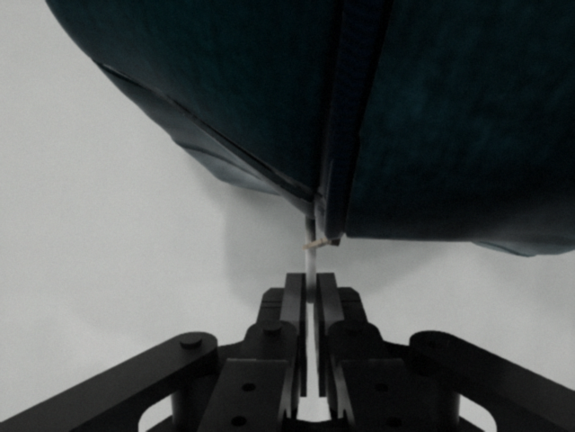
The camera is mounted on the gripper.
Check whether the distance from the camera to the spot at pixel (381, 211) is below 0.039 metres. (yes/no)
no

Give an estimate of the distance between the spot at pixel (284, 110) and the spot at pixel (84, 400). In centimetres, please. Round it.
I get 7 centimetres.

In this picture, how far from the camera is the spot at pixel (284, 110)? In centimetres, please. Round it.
Somewhere near 6 centimetres.

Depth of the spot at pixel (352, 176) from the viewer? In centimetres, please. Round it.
About 7 centimetres from the camera.

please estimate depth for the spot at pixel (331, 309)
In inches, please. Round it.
Roughly 5 inches from the viewpoint.

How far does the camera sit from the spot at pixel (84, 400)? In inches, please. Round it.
Approximately 4 inches.

